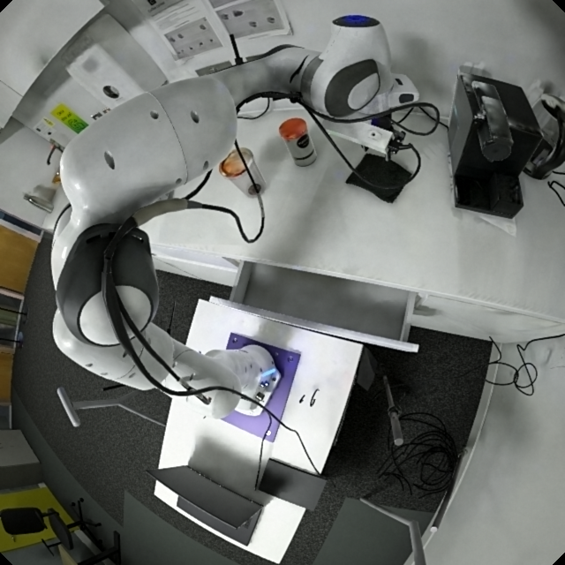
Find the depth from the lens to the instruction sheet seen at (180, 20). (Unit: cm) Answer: That's 47.9 centimetres.
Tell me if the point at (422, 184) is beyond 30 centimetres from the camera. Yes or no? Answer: yes
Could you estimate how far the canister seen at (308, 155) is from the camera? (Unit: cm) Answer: Roughly 69.8 centimetres from the viewpoint.
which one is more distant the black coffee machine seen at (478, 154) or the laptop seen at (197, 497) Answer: The laptop, by depth.
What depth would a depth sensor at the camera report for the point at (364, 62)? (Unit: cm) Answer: It's roughly 26.8 centimetres from the lens.
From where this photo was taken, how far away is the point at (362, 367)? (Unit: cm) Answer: Approximately 92.5 centimetres.
